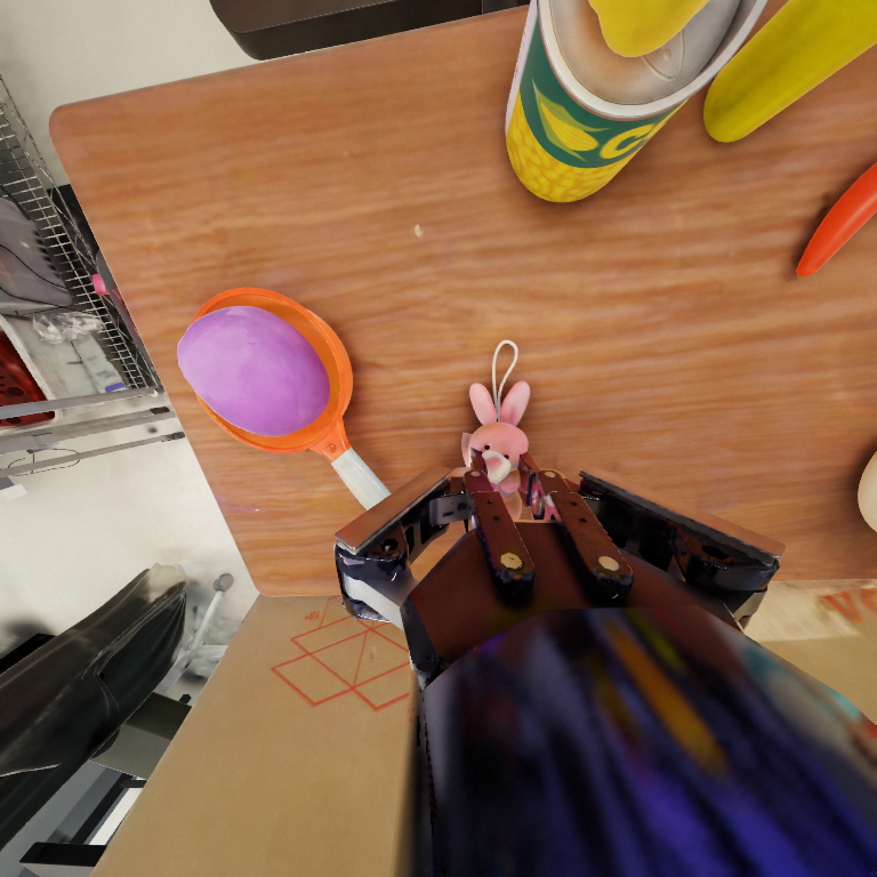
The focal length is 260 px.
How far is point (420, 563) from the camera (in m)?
0.22
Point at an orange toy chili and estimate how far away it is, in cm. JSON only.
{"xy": [836, 233], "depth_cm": 12.4}
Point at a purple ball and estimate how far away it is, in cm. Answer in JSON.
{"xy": [218, 347], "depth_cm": 11.2}
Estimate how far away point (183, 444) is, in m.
1.06
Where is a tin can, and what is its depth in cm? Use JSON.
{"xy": [569, 147], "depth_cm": 10.0}
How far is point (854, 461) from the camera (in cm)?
17.3
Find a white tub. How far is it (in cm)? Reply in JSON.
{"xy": [46, 363], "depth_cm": 73.8}
